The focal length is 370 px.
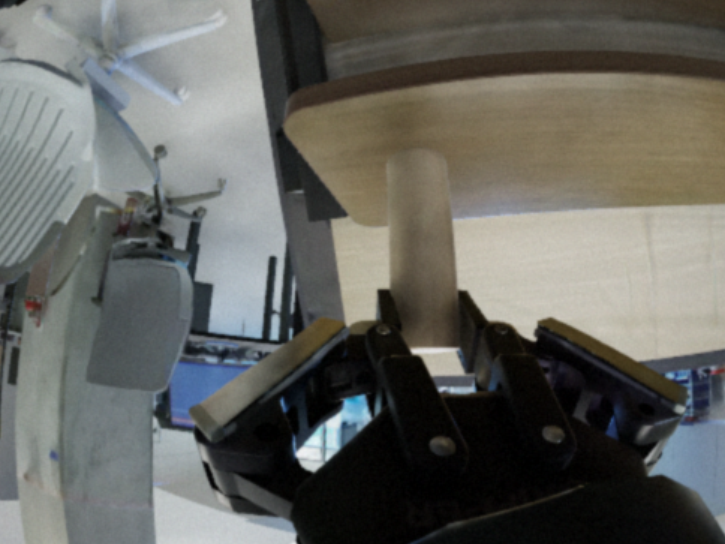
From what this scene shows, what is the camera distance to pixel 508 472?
6.6 centimetres

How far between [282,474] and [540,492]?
0.180ft

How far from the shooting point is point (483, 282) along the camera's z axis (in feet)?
1.001

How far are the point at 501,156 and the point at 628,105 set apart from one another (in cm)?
8.0

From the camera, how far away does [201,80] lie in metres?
1.102

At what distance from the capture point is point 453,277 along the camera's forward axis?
0.495 feet

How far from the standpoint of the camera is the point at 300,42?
0.245m

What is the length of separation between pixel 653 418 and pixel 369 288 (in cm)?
27.1

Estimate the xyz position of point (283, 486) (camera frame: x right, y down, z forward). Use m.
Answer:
(-0.017, 0.046, 0.070)

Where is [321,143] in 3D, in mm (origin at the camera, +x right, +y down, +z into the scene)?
(-22, -70, 195)

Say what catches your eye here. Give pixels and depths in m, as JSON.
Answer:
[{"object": "wooden column", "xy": [427, 292], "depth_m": 0.144}]

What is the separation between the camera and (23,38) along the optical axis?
722 mm

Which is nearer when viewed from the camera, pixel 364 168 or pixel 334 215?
pixel 364 168

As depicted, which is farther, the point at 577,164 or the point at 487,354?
the point at 577,164

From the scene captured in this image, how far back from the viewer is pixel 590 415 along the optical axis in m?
0.103

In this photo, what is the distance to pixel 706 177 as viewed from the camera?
0.183m

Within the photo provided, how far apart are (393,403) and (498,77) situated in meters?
0.140

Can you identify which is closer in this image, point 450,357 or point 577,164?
point 577,164
